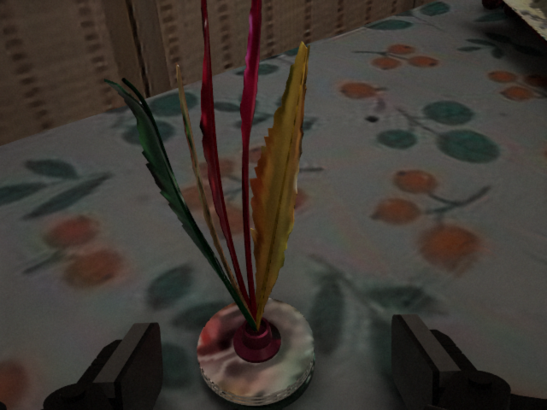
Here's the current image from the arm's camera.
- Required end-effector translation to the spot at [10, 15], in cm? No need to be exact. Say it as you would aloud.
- Twenty centimetres left, then fifteen centimetres up, then twenty-five centimetres forward.
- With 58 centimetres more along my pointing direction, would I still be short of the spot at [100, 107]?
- No.
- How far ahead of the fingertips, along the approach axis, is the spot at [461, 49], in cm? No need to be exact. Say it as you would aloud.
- Twenty-six centimetres.
